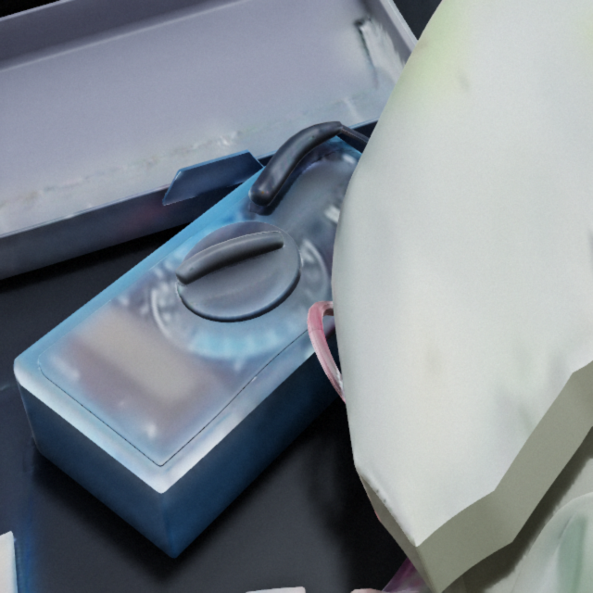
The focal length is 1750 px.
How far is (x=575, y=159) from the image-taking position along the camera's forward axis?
16.70 inches

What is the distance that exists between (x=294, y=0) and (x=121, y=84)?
6.7cm

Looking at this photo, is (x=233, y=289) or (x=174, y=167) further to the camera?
(x=174, y=167)

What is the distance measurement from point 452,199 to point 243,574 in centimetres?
11.4

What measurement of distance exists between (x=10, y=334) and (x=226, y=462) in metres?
0.09

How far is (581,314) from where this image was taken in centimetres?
40.7

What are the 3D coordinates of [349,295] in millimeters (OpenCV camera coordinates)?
(13, 0, 436)

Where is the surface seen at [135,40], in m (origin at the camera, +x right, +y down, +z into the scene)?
(-0.054, -0.085, 0.583)

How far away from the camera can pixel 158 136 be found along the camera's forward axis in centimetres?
55.5

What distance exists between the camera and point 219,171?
0.51m

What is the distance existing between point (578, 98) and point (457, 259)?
51 mm

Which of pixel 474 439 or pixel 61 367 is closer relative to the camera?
pixel 474 439

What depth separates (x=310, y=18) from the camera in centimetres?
58.4

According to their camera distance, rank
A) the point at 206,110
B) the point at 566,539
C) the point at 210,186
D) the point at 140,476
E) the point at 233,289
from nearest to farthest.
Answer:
the point at 566,539
the point at 140,476
the point at 233,289
the point at 210,186
the point at 206,110

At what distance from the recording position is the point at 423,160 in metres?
0.44

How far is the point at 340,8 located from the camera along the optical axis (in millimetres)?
586

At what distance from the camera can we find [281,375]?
462 millimetres
